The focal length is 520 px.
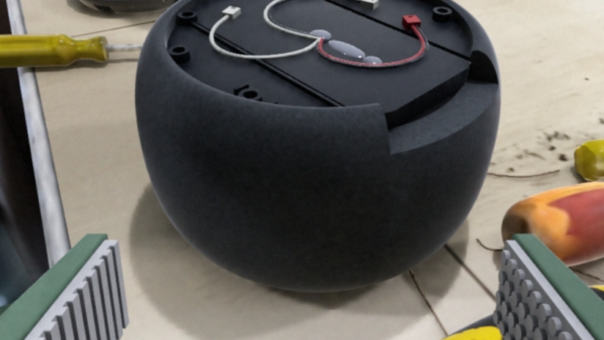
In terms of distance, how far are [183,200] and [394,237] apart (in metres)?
0.081

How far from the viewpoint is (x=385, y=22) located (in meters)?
0.234

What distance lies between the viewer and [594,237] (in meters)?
0.220

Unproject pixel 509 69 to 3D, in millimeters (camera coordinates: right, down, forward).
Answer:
(156, -76, 386)

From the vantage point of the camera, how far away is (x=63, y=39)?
1.241ft

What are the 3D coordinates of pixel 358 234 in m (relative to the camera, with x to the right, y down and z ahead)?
(0.020, 0.023, 0.185)

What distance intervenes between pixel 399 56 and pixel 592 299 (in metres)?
0.134

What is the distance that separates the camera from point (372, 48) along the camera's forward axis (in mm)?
212

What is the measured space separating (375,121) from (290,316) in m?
0.100

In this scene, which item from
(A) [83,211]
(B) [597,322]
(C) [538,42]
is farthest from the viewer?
(C) [538,42]

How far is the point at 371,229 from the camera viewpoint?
0.185 metres

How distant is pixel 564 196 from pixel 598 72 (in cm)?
20.8

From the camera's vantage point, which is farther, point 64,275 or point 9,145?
point 9,145

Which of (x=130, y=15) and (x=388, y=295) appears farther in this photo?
(x=130, y=15)

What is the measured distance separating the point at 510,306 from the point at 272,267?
0.105m

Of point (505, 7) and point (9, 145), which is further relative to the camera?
point (9, 145)

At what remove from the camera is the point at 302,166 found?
17.0 centimetres

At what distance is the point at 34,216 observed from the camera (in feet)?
4.222

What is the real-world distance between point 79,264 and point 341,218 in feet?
0.311

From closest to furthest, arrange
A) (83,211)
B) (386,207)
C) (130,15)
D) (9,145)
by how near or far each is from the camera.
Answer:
(386,207)
(83,211)
(130,15)
(9,145)

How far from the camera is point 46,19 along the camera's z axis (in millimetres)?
455

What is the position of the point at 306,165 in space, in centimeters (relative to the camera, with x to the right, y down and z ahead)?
(0.2, -0.1, 17.0)

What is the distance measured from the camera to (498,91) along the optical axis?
205 millimetres
